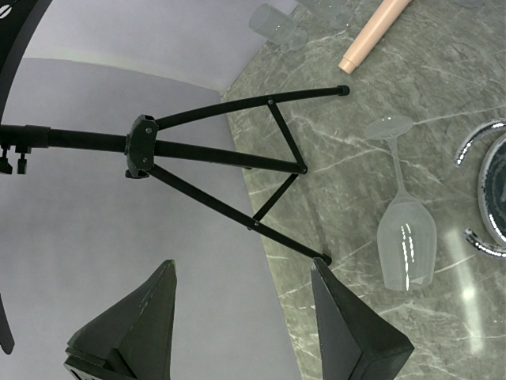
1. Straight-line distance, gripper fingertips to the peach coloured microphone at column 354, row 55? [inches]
13.9
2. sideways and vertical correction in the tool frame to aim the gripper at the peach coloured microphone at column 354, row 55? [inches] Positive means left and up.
-6.5, 8.6
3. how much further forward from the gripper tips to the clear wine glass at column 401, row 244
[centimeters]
6.2
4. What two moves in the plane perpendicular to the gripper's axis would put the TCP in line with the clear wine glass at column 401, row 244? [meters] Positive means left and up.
-0.161, -0.016
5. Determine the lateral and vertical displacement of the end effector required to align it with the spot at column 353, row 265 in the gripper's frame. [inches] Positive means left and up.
-6.4, -4.1
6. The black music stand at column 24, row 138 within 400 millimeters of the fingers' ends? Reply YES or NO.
YES
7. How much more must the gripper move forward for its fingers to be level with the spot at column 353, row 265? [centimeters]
16.0
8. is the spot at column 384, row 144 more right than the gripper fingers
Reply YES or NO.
YES
